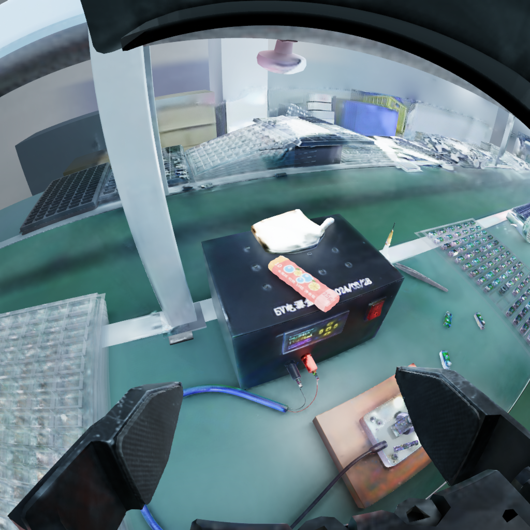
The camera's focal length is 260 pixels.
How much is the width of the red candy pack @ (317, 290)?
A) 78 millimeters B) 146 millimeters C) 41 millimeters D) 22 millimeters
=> D
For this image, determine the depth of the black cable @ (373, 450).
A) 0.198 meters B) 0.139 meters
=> A
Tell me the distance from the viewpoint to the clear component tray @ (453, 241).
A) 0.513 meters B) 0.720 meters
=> A
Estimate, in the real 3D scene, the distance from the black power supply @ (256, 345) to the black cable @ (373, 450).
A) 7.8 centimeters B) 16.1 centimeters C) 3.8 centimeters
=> B
